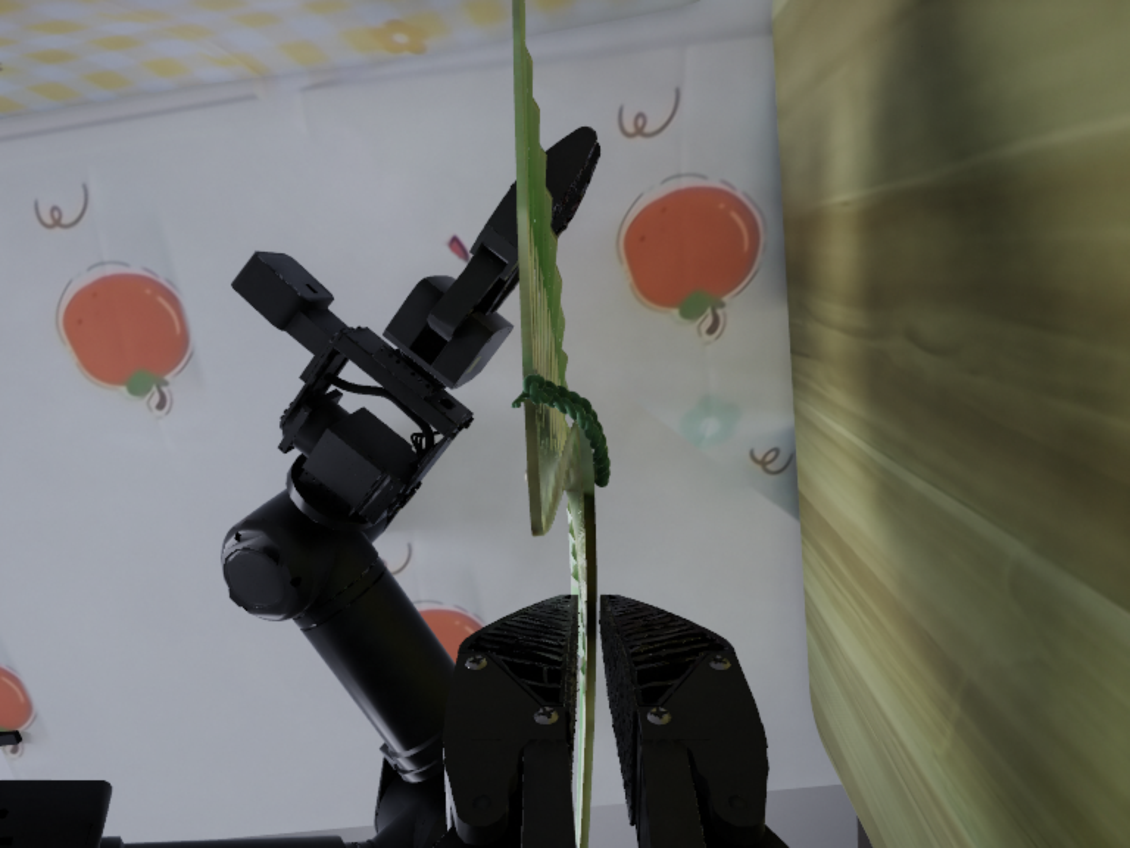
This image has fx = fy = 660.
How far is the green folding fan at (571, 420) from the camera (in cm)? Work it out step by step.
Real size ≈ 2.1 cm
Edge pixels: (525, 427), (597, 417)
Size in pixels = √((597 - 525)² + (427 - 417)²) = 73 px
Distance from the camera = focal length × real size / size in pixels = 660 × 2.1 / 73 = 19.0 cm
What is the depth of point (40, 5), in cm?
34.3
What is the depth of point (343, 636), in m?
0.47
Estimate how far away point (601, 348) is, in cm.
53.1
